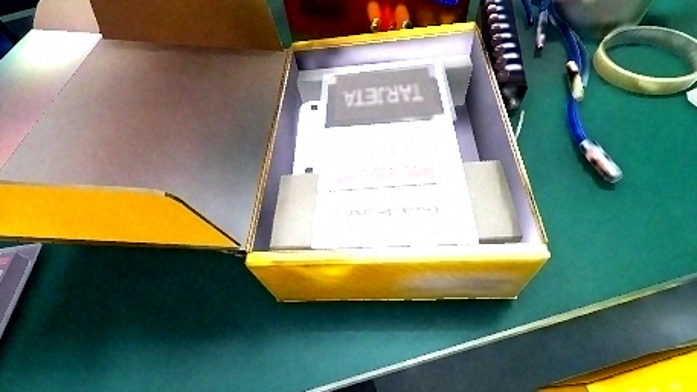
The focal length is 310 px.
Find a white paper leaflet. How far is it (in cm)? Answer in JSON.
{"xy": [423, 220], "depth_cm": 19.5}
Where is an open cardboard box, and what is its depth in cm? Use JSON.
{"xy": [63, 136], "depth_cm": 21.4}
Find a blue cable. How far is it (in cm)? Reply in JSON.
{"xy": [581, 63], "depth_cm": 31.4}
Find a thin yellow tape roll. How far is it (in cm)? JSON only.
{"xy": [607, 69], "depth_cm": 29.7}
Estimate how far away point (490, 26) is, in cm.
32.2
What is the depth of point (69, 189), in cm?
12.5
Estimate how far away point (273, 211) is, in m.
0.218
